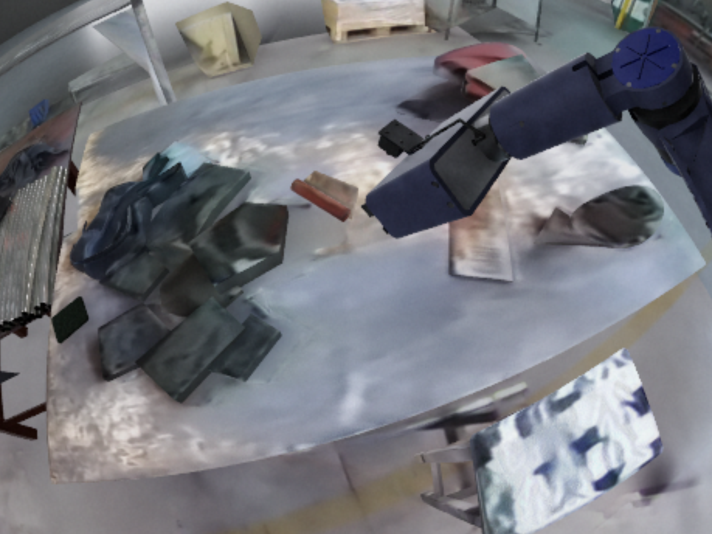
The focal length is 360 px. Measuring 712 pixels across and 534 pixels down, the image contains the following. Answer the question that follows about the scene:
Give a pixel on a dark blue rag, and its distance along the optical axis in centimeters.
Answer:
(114,224), 46.1 centimeters

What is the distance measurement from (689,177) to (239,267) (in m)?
0.438

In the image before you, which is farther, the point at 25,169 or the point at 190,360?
the point at 25,169

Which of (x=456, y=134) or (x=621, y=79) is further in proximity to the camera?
(x=456, y=134)

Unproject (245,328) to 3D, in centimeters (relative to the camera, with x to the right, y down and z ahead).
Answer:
(-12.6, 7.0, 39.5)

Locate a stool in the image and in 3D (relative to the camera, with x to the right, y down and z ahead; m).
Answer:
(515,502), at (0.226, 0.328, 0.396)

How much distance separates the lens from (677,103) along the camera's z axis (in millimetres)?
128

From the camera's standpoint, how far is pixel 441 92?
68.1 cm

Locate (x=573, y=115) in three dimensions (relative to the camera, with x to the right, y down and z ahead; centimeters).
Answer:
(12.8, -8.9, 17.3)

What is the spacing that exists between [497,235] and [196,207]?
44.1 cm

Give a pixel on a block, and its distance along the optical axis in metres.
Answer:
(317, 193), 0.479 metres

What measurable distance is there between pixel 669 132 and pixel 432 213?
0.550 feet

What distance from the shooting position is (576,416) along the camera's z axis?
451mm

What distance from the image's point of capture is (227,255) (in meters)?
0.438

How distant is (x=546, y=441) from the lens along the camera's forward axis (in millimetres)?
437

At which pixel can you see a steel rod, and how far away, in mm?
(47, 238), 469 mm

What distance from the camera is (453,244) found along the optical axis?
0.480 metres

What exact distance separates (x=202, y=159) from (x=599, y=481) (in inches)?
32.97

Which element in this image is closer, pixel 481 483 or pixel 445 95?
pixel 481 483

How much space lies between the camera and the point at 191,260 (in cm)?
45.8

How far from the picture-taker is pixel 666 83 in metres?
0.118
